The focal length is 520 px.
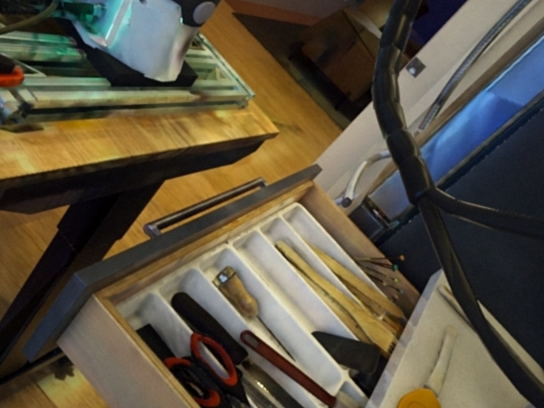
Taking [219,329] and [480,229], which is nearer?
[219,329]

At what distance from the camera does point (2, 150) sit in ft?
1.72

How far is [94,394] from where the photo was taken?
1371 mm

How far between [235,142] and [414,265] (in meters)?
0.46

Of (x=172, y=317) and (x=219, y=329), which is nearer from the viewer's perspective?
(x=172, y=317)

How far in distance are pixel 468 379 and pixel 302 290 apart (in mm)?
293

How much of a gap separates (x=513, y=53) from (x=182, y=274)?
725 mm

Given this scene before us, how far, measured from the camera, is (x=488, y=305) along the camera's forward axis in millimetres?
1007

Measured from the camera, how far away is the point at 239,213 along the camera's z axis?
78.9 centimetres

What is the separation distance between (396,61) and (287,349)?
0.67 metres

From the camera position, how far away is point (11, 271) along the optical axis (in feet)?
4.81

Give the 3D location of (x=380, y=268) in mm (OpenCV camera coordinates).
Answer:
(221, 131, 1049)

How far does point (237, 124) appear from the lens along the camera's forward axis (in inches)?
35.79

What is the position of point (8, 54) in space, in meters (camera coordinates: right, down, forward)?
(-0.295, -0.167, 0.586)

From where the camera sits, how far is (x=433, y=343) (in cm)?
78.3

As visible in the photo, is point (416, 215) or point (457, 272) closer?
point (457, 272)

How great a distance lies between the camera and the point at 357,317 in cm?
89.8
